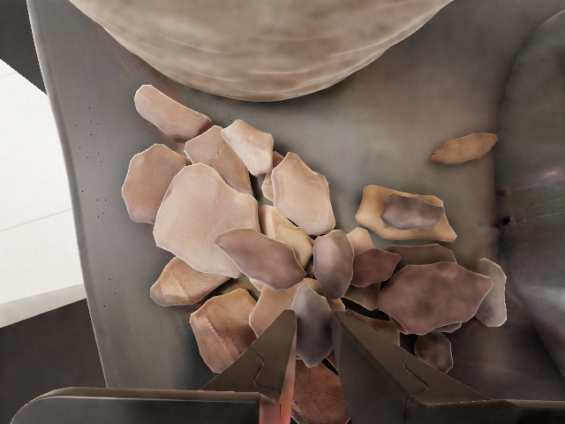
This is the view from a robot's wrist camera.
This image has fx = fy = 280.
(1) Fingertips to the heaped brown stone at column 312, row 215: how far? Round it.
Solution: 2 in.
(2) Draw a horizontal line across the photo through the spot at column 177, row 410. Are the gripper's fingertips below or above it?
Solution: Above.
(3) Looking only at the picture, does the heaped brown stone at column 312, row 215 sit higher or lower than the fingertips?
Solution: Higher.
